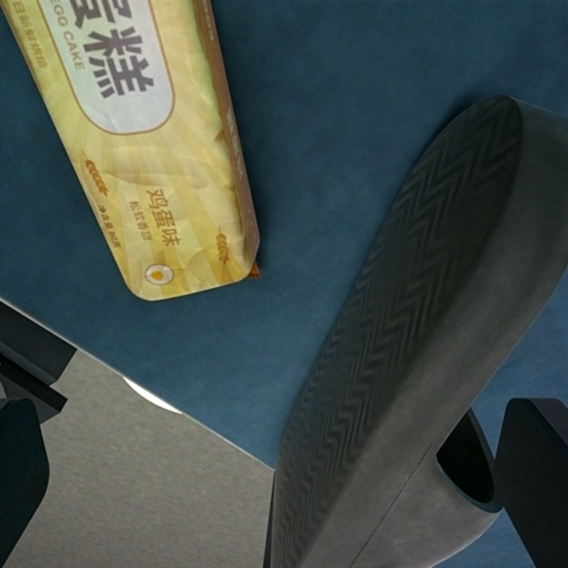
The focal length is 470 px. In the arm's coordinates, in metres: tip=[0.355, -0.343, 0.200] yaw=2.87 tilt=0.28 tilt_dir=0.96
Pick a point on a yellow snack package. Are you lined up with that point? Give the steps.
Yellow snack package: at (176, 223)
Where the gripper would land: (306, 162)
Gap right in the image ≈ -0.047 m
Gap up in the image ≈ -0.012 m
Image right, in the arm's axes = (cos(yaw), sin(yaw)) = (cos(2.87), sin(2.87)) = (-0.963, 0.268)
Image up, in the arm's axes = (-sin(yaw), cos(yaw)) = (-0.268, -0.963)
Move = gap right × image right + gap up × image up = -0.047 × (-0.963, 0.268) + (-0.012) × (-0.268, -0.963) = (0.048, -0.001) m
New position = tip + move = (0.355, -0.343) + (0.048, -0.001) = (0.403, -0.344) m
Distance to move = √(0.048² + (-0.001)²) = 0.048 m
Lined up (within 0.02 m)? 0.048 ≥ 0.02, so no
